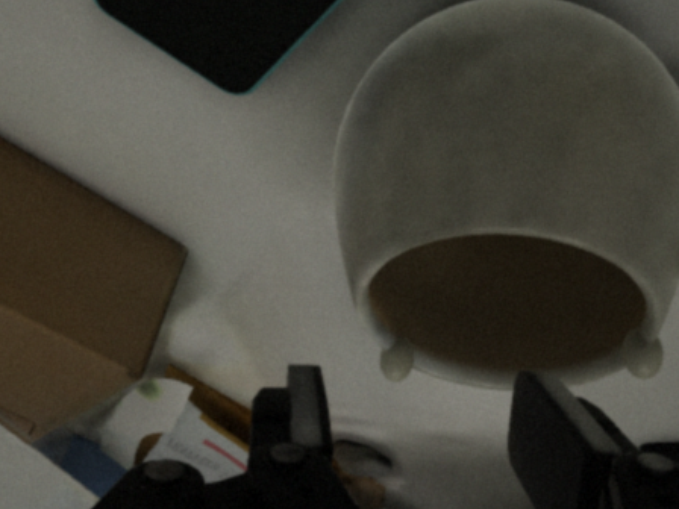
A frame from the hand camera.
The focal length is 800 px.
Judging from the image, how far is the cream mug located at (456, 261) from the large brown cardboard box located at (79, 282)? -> 7 in
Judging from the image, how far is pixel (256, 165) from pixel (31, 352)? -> 5 in
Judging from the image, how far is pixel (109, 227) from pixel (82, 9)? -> 5 in
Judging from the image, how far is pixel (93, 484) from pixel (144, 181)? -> 14 in
